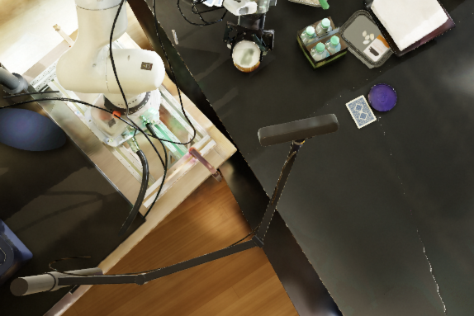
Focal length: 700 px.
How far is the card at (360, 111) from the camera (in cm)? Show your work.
Actual size ≈ 8.6 cm
Opposite edges: (354, 99), (367, 123)
Size in pixels = √((367 - 354)² + (123 - 99)²) = 27 px
Distance = focal length × actual size / size in pixels = 700 × 8.6 / 27 = 223.0 cm
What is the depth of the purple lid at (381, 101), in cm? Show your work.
Actual size ≈ 9.2 cm
Opposite edges: (381, 83), (381, 112)
Size in pixels = 112 - 83 = 29 px
Distance = focal length × actual size / size in pixels = 700 × 9.2 / 29 = 222.1 cm
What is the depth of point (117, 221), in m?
1.988
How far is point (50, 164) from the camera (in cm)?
200.2
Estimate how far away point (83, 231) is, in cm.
197.6
